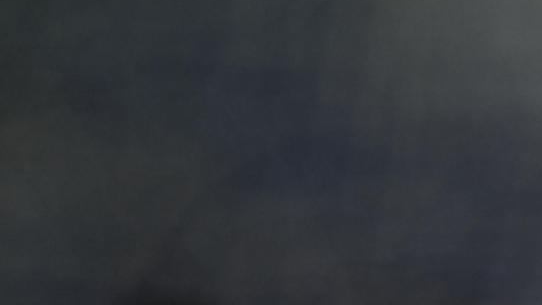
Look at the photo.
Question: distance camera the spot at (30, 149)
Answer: 9.5 cm

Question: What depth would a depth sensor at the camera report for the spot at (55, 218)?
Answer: 9.8 cm

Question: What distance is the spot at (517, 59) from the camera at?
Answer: 9.2 cm

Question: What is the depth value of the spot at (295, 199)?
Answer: 9.7 cm

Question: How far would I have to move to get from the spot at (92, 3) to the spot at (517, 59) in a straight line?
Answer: 5.1 cm

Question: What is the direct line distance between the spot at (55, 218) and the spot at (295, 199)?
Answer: 3.1 cm

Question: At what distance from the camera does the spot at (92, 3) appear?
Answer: 8.9 cm

